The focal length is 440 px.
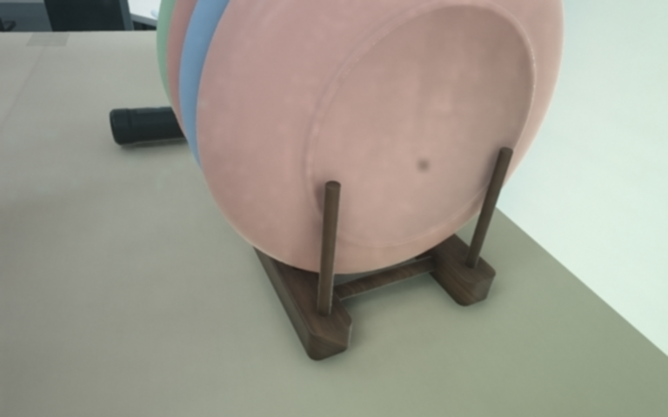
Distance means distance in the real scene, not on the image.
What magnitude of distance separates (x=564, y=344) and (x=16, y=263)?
317 mm

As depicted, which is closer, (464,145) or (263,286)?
(464,145)

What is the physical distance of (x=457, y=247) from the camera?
267 mm

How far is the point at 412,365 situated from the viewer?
0.720 ft

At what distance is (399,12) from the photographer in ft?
0.491

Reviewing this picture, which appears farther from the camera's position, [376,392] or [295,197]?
[376,392]

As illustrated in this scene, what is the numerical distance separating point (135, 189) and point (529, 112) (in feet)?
0.907

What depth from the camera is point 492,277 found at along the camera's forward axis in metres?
0.247

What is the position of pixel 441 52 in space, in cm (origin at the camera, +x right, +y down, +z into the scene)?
(4.1, -6.0, 16.7)

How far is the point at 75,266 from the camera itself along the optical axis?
10.30 inches

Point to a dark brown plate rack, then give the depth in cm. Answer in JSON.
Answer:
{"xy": [459, 274], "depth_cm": 24.7}

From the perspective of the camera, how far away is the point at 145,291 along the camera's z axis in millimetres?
249

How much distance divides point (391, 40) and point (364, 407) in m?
0.157

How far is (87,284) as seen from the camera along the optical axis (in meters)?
0.250

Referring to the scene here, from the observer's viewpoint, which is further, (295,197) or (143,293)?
(143,293)

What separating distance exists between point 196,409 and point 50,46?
0.629 metres

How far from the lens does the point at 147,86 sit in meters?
0.513

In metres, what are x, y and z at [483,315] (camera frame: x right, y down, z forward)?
(0.085, 0.061, 0.250)
